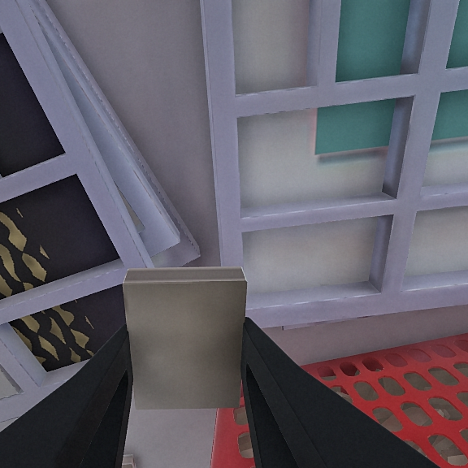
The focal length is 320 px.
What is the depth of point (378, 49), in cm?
16.3
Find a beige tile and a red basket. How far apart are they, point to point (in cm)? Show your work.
Beige tile: pixel (198, 355), depth: about 10.6 cm
Red basket: pixel (396, 362), depth: about 27.2 cm
Offset across the image: about 18.7 cm
Depth offset = 27.2 - 10.6 = 16.6 cm
Straight-line distance = sqrt(offset across the image^2 + depth offset^2) = sqrt(18.7^2 + 16.6^2) = 25.0 cm
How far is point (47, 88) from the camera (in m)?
0.14
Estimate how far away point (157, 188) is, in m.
0.19
